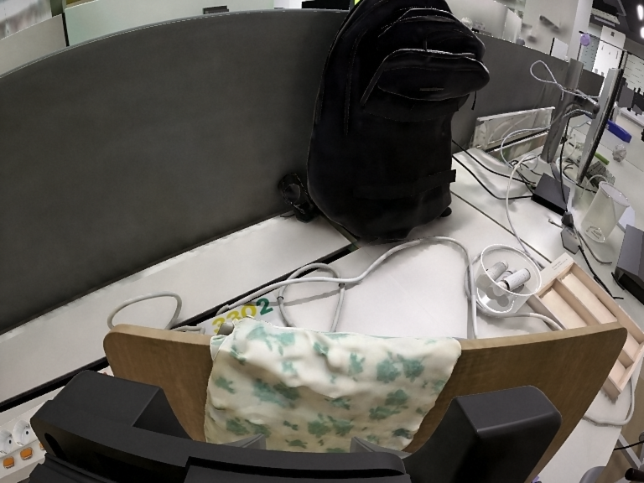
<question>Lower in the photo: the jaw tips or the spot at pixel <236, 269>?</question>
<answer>the jaw tips</answer>
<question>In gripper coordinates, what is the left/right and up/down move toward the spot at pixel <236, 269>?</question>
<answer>left by 139 mm, down by 52 mm</answer>
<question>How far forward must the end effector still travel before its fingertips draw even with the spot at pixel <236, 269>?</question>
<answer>406 mm</answer>
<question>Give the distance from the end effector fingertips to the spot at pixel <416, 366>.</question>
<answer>71 mm</answer>
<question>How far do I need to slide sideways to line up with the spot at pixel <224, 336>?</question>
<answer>left by 48 mm</answer>
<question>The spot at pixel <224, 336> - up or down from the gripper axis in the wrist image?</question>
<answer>up</answer>
